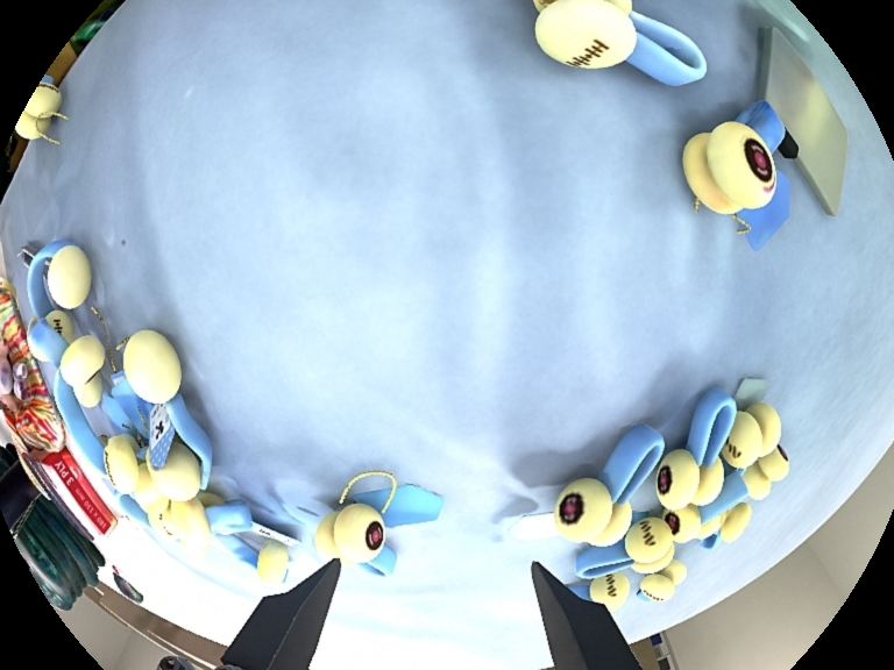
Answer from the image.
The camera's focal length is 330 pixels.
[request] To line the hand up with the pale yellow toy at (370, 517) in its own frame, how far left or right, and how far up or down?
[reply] 4.5 centimeters to the left, 3.7 centimeters down
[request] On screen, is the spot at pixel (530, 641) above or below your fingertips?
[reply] below
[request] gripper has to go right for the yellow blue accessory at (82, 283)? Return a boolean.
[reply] false
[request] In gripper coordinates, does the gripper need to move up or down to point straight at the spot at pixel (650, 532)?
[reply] down
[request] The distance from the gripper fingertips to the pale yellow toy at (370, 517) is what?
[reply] approximately 10.8 centimeters
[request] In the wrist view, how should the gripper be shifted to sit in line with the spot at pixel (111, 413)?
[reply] 30.3 centimeters to the left, 0.9 centimeters up
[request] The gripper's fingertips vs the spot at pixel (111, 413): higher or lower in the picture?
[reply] lower
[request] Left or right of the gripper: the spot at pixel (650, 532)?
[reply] right
